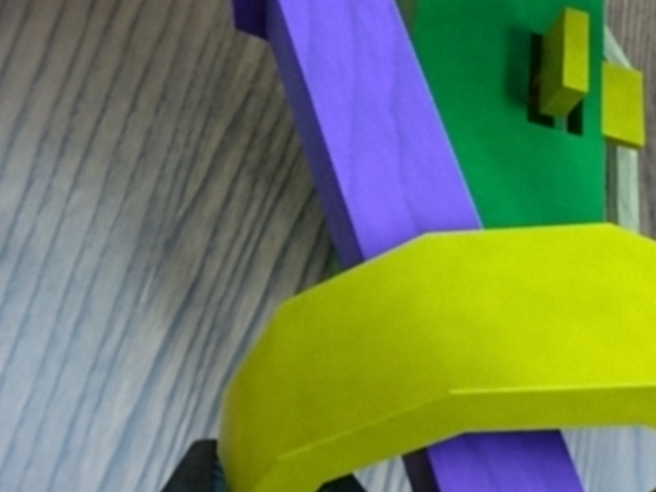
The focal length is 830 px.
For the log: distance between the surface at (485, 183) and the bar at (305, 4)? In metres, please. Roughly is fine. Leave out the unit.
0.12
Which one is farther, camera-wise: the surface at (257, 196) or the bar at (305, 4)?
surface at (257, 196)
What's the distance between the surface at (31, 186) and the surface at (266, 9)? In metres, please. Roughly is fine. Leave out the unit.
0.18
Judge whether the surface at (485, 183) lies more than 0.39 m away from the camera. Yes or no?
no
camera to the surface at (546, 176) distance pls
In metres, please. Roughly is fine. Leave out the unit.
0.22
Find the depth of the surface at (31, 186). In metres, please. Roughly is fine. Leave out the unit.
0.26
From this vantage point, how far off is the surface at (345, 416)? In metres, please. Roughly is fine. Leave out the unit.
0.07
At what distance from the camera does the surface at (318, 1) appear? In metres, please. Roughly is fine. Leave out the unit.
0.10
